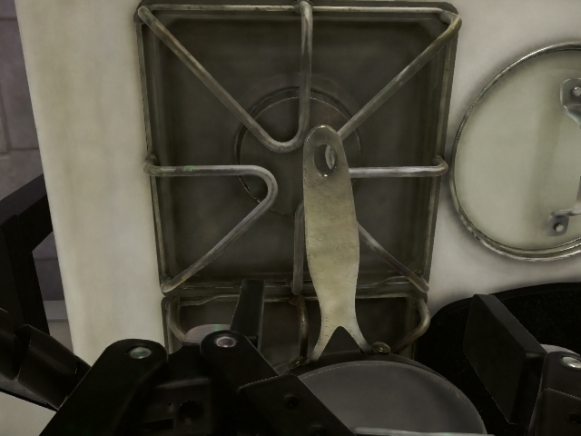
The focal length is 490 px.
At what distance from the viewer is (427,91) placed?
374 mm

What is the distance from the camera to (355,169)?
1.108 feet

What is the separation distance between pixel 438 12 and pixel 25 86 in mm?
1140

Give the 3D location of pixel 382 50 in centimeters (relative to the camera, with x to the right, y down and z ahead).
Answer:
(6.9, -12.5, 36.4)

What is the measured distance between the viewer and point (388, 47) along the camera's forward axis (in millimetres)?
364

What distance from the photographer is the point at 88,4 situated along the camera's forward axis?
320 mm

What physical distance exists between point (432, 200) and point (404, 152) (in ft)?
0.148

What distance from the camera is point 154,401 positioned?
0.107m

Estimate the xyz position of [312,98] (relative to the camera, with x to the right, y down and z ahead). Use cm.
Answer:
(1.6, -8.4, 34.1)

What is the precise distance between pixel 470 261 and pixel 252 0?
0.872 feet

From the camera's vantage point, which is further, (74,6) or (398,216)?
(398,216)

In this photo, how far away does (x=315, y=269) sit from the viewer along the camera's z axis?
278 millimetres

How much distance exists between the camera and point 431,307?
0.421 m

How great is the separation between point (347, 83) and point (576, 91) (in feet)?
0.525

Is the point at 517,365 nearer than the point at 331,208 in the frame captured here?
Yes

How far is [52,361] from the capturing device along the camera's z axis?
11.1cm

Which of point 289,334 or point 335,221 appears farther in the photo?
point 289,334

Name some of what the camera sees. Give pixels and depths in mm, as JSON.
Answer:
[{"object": "grey frying pan", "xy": [405, 391], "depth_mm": 400}, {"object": "grate", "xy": [455, 24], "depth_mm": 309}]
